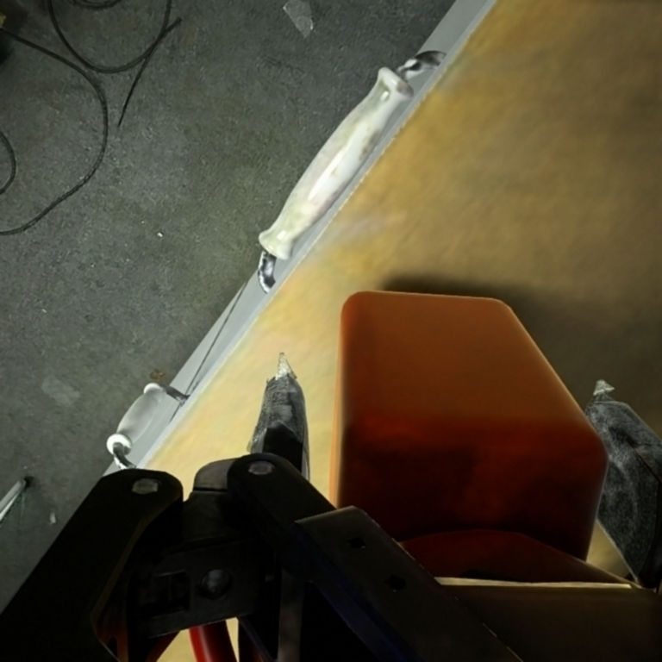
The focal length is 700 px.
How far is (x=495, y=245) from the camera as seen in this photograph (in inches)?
9.67

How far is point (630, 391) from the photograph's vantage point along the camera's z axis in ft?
0.863

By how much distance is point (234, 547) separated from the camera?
0.357ft

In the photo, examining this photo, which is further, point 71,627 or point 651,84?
point 651,84

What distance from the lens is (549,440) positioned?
0.141 metres

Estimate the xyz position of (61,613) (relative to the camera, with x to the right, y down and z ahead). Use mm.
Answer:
(-32, 34, 83)

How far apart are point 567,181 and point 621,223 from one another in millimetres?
25

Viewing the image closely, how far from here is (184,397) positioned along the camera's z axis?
620 mm

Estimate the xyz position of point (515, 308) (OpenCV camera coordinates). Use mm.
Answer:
(67, -8, 253)

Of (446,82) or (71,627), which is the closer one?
(71,627)

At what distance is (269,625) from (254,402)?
0.523 feet

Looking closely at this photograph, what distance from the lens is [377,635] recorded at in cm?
7.9

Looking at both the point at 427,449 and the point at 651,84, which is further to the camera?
the point at 651,84

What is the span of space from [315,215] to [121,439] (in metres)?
0.271

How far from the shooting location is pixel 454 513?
0.144 m

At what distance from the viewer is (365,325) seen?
193 millimetres

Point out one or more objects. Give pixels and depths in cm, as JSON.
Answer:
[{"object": "counter drawer", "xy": [349, 158], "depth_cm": 31.4}]

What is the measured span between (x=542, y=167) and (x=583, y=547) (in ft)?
0.442
